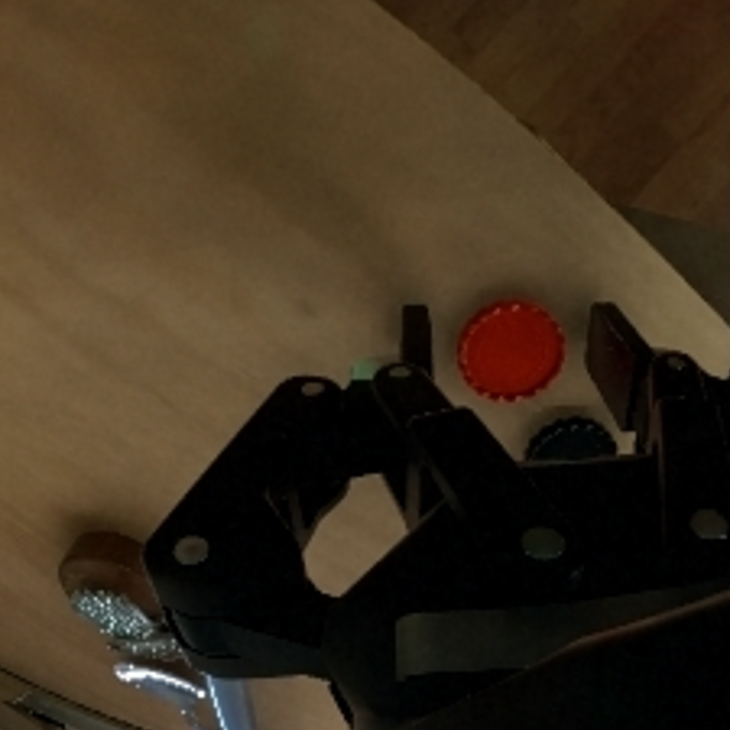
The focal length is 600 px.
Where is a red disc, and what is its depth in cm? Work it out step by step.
Location: (520, 348)
Endpoints: (457, 350), (564, 350)
Size in pixels = 564 - 457 = 107 px
Physical size ≈ 3.2 cm
Distance = focal length · physical size / size in pixels = 600 · 3.2 / 107 = 17.9 cm
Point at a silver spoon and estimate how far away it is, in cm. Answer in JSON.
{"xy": [170, 692], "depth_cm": 24.4}
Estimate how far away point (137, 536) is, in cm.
20.4
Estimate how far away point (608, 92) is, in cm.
86.4
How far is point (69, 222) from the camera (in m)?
0.159
